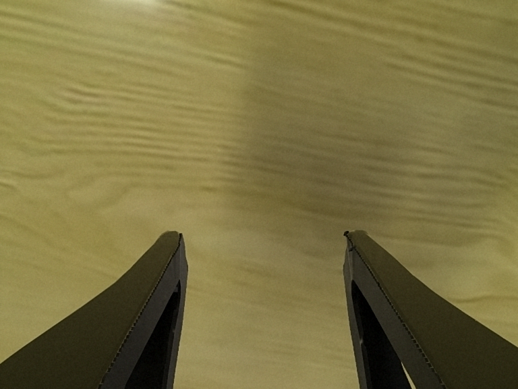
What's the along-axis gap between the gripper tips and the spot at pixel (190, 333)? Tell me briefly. 11.7 cm forward.
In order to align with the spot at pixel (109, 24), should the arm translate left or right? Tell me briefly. left
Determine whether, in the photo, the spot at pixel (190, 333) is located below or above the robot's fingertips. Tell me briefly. In the photo, the spot at pixel (190, 333) is below the robot's fingertips.
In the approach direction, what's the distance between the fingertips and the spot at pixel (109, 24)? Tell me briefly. I'd say 12.2 cm.
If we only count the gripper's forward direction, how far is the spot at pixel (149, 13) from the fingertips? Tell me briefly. About 12.2 cm along the axis.
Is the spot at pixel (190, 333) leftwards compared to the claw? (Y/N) Y.
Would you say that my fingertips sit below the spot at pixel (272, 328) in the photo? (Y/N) N.
